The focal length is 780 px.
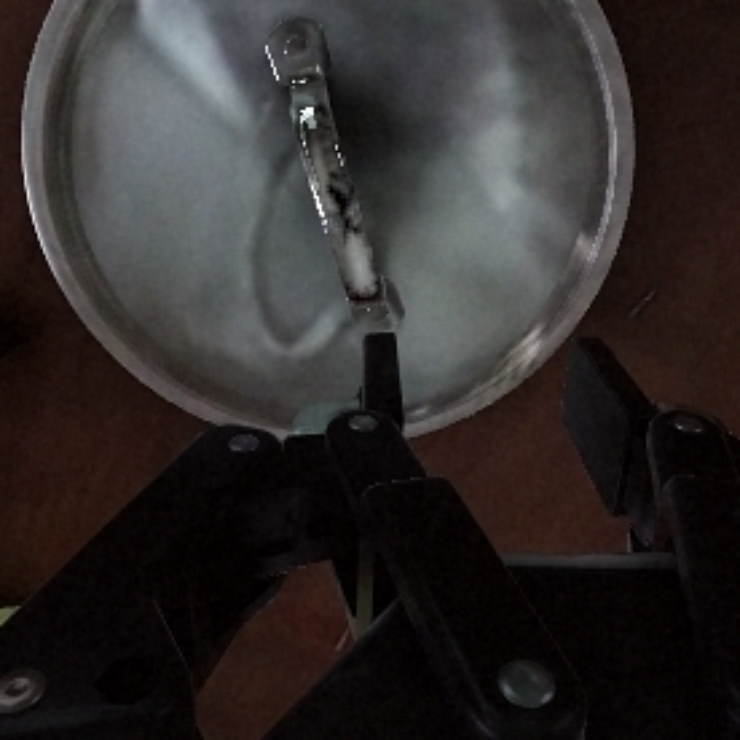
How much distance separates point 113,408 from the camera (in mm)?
320

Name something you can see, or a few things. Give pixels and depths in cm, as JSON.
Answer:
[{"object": "steel pot lid", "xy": [215, 162], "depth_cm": 24.0}]

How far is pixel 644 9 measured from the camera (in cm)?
26.3

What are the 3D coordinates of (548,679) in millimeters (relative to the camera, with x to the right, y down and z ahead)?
(17, 29, 76)

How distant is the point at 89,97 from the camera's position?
235mm

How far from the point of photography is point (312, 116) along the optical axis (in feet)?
0.664

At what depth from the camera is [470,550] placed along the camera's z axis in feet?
0.305

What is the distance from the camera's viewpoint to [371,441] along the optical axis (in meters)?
0.121

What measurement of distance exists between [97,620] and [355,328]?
0.186 meters

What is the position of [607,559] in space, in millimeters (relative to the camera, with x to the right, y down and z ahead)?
(31, 24, 103)

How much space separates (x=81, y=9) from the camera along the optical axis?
0.223 meters

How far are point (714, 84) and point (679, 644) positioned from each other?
24.9 cm

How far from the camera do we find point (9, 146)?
27.5 centimetres
